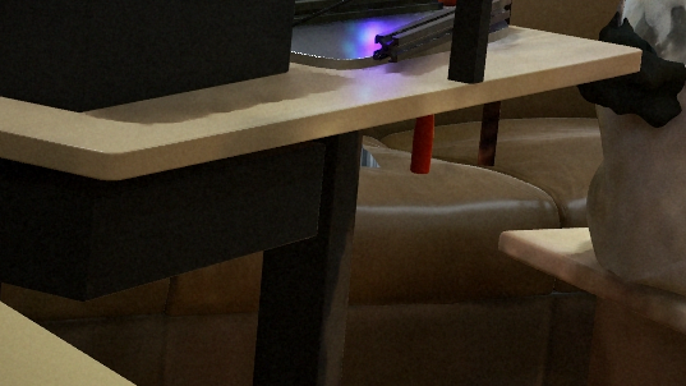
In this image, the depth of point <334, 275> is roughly 3.58 m.
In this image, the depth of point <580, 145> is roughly 4.49 m.
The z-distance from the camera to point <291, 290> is 3.59 m.
